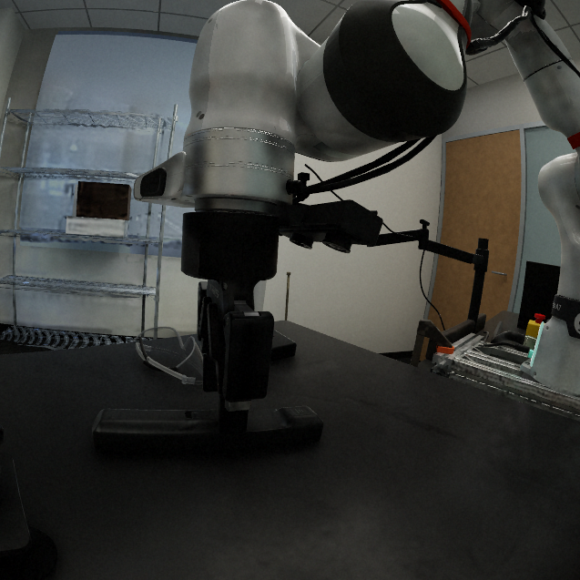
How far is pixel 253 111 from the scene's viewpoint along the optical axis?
195mm

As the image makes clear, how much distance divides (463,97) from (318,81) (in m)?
0.099

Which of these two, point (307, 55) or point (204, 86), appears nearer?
point (204, 86)

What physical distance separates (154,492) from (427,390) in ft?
1.280

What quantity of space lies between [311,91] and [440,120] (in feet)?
0.304

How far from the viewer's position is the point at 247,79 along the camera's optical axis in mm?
188

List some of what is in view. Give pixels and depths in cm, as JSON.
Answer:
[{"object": "dark grey bar", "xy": [264, 432], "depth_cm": 27.0}, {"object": "clear safety glasses", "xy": [193, 365], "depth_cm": 37.0}]

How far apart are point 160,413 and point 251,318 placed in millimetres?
142

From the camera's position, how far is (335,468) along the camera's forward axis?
10.23 inches

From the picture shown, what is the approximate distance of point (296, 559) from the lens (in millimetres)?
158

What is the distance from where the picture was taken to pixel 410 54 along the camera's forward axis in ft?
0.449

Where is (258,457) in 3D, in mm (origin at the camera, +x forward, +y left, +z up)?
(263, 23, -150)

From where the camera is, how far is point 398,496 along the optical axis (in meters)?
0.224

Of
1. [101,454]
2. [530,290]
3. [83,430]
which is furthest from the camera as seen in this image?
[530,290]

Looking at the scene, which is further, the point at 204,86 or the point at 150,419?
the point at 150,419

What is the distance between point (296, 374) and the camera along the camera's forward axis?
1.518 feet

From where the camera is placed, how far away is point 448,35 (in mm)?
149

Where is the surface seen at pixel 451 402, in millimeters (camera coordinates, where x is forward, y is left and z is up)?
(401, -230, -156)
